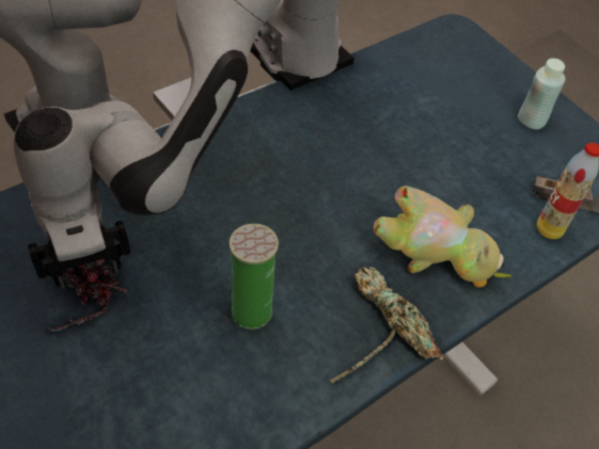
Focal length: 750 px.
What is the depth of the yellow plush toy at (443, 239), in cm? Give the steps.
Actual span ≈ 23.1 cm
Endpoints: (377, 219), (502, 258)
Span in pixels = √((502 − 377)² + (258 − 219)²) = 131 px
Distance = focal length × actual span ÷ span in pixels = 750 × 23.1 ÷ 131 = 132.3 cm
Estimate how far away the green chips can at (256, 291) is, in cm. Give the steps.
Actual span ≈ 6.3 cm
Endpoints: (231, 291), (273, 292)
Span in pixels = √((273 − 231)² + (292 − 291)²) = 42 px
Distance = focal length × actual span ÷ span in pixels = 750 × 6.3 ÷ 42 = 112.5 cm
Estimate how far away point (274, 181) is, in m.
1.416
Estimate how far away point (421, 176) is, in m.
1.488
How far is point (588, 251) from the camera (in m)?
1.445
